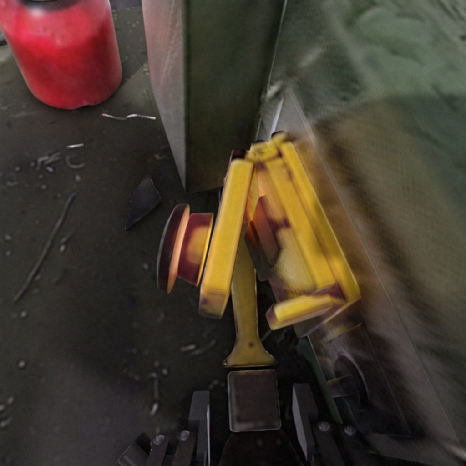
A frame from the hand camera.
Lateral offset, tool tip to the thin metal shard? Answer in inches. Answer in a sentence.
The lateral offset of the thin metal shard from the gripper fingertips is 2.5 in left.
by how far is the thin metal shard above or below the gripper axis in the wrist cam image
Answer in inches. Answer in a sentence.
To bring the jaws onto the thin metal shard vertically in the wrist view, the gripper should travel 3.2 in up.
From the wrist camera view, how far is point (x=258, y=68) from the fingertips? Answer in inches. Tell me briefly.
Point (x=258, y=68) lies roughly 5.9 in from the fingertips.
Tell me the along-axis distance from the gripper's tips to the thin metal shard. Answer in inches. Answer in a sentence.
The axial distance from the jaws to the thin metal shard is 3.3 in.
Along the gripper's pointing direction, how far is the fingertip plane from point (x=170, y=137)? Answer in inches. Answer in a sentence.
Moving straight along its axis, the tool tip reaches the level of point (x=170, y=137) after 2.8 in.
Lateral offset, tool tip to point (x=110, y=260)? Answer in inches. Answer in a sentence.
To line the gripper up with point (x=110, y=260), it needs to move 3.1 in left.
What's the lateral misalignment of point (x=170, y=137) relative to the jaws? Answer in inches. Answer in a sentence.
With respect to the gripper tips, the lateral displacement of point (x=170, y=137) is 1.7 in left.
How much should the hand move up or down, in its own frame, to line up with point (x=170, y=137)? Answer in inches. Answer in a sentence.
In the tool frame, the up-or-down offset from the tool line to point (x=170, y=137) is 4.7 in up.
